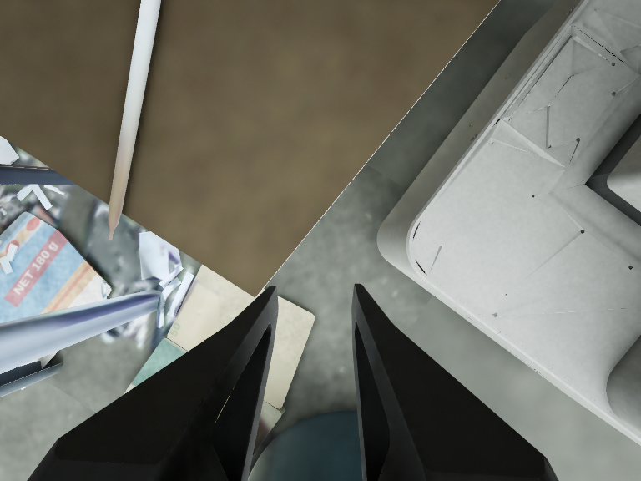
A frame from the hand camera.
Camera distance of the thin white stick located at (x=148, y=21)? 19.9 centimetres
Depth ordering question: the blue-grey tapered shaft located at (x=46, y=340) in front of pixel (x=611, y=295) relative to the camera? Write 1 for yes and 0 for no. 0
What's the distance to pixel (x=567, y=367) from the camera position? 30.5 centimetres
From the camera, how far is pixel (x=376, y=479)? 7.7 centimetres
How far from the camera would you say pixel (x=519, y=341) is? 30.5 centimetres
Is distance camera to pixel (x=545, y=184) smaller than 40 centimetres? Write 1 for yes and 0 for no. 1
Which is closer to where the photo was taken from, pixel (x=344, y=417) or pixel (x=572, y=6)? pixel (x=572, y=6)
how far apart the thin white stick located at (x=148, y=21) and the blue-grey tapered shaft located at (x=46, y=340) 42.1 centimetres
